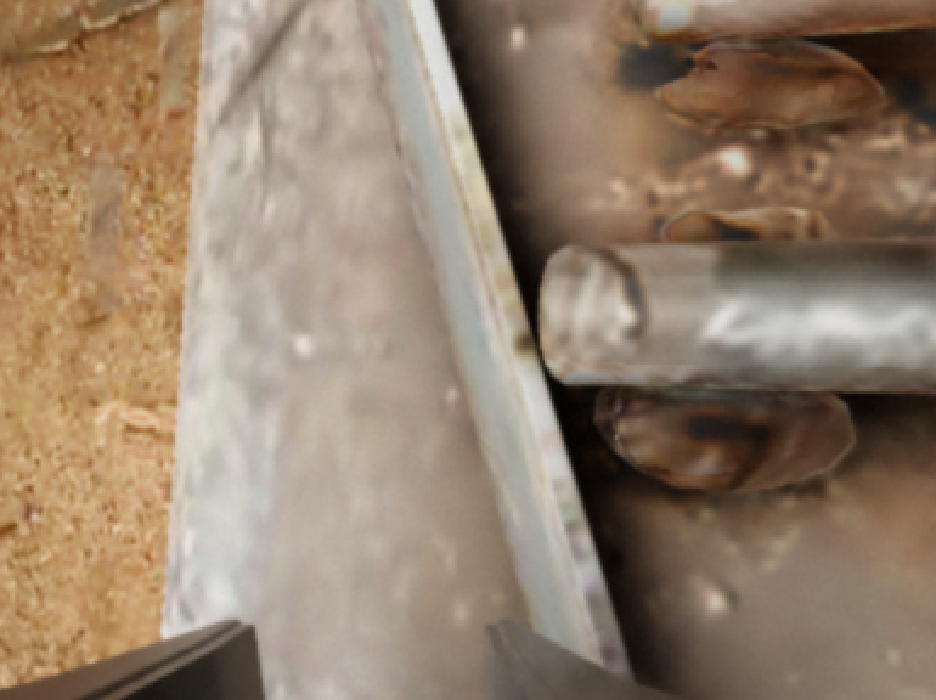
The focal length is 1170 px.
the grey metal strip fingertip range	6.0 centimeters.
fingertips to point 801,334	4.8 centimeters.
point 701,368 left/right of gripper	Right.
